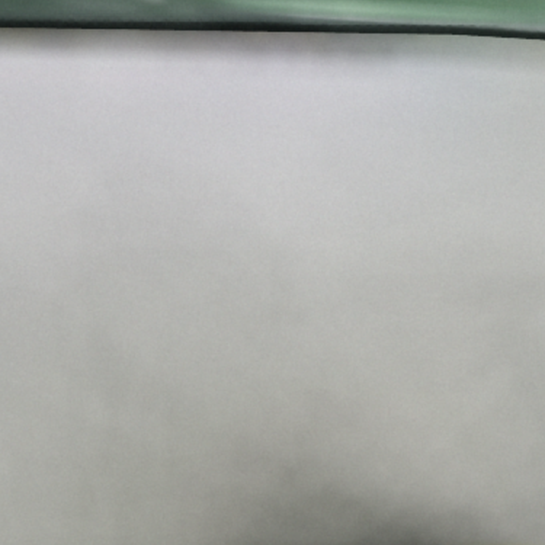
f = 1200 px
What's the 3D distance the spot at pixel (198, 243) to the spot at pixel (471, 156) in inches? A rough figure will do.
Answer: 1 inch
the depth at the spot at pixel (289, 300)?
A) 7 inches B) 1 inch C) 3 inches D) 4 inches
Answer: D
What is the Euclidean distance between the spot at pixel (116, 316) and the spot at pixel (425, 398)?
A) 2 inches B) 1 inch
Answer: B
